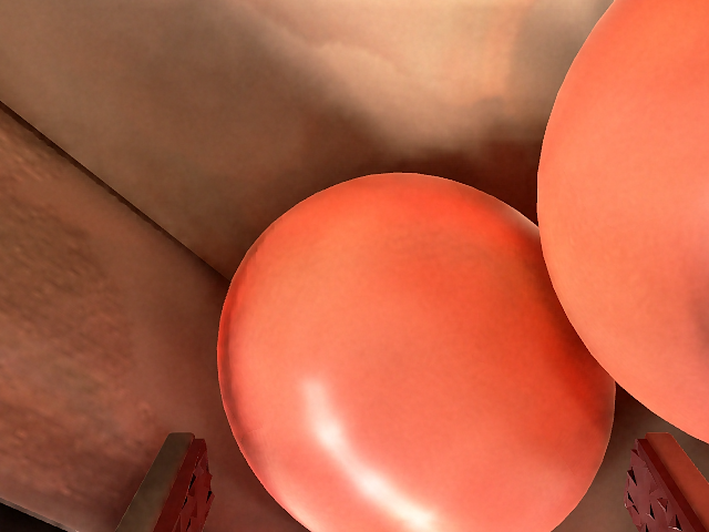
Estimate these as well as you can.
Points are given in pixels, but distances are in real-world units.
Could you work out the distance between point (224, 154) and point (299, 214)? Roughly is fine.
0.04 m.
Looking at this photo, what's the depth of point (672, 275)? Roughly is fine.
0.08 m.
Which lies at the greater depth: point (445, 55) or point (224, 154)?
Point (224, 154).
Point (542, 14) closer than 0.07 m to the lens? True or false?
False.
